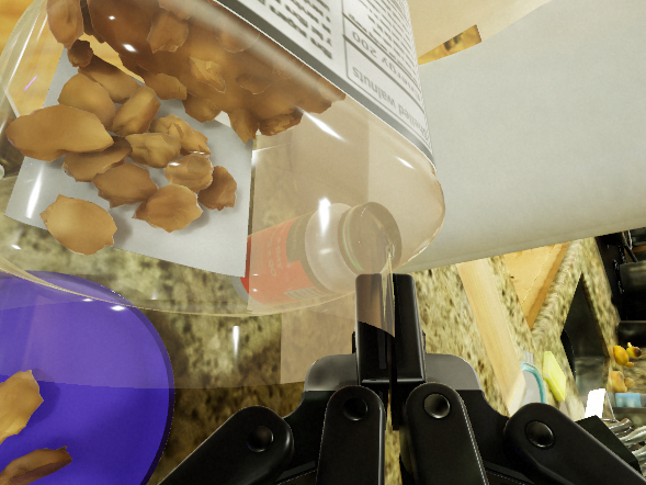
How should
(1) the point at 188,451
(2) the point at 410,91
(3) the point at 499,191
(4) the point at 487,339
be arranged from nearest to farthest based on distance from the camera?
(2) the point at 410,91 → (1) the point at 188,451 → (3) the point at 499,191 → (4) the point at 487,339

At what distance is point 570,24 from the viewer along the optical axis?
0.234 meters

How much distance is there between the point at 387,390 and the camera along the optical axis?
0.299 ft

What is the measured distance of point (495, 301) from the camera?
2.591 feet

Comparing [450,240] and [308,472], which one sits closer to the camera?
[308,472]

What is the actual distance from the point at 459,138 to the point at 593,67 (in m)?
0.081

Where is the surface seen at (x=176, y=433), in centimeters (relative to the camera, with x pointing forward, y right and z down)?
(22.8, -7.7, 10.1)

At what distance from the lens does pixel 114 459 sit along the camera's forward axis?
0.204 meters

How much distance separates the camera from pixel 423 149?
123 millimetres

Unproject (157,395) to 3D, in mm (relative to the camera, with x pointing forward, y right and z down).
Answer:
(214, -81, 76)

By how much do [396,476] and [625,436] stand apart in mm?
577

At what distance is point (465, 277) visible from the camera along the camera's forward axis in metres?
0.719

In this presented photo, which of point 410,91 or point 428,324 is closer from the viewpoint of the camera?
point 410,91

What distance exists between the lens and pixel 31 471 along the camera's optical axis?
172 mm

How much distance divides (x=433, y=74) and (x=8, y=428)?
0.287 meters

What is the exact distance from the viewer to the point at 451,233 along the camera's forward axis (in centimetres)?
28.2
